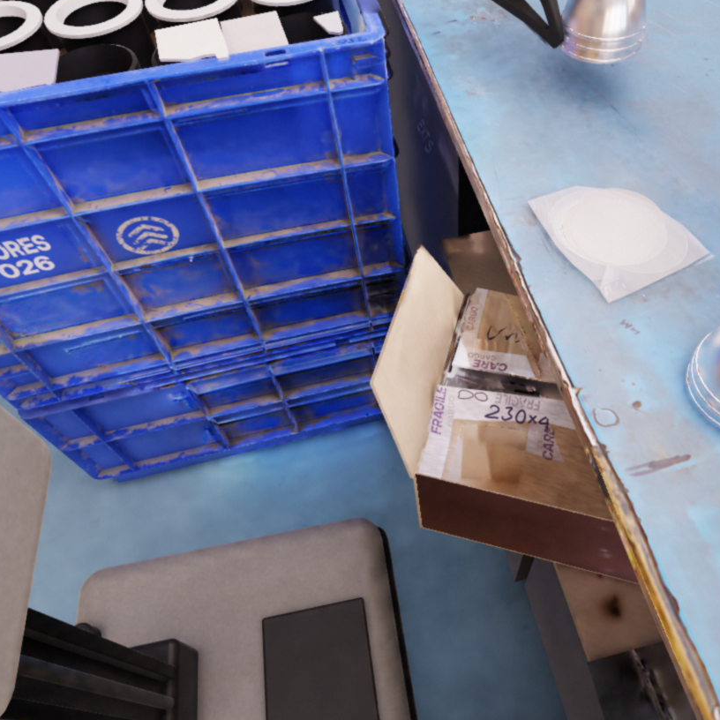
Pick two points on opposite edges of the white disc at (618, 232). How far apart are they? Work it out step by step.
Actual size ≈ 6.7 cm
Opposite edges: (571, 232), (666, 232)
Size in the image = 666 − 571 = 95 px
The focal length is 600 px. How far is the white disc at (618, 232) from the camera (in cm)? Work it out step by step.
Distance = focal length × actual size / size in the image = 600 × 6.7 / 95 = 42.3 cm
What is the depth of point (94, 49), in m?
0.694
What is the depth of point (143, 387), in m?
0.988
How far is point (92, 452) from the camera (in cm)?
111.7
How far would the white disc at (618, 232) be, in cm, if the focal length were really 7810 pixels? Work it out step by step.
Distance = focal length × actual size / size in the image = 7810 × 6.7 / 95 = 550.8 cm
